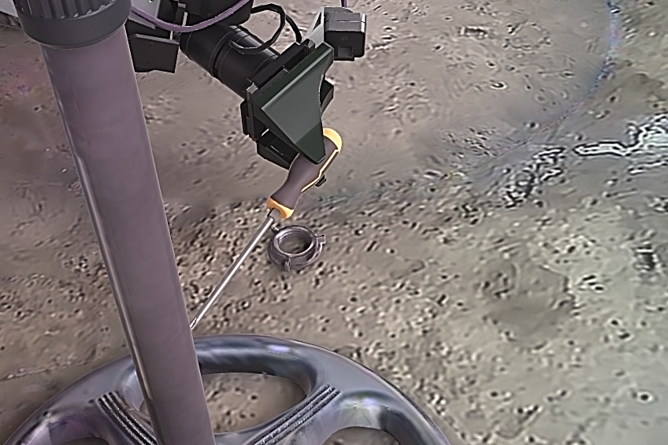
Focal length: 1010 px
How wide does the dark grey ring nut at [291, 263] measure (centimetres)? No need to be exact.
5cm
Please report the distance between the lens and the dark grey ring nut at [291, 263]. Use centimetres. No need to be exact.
100cm
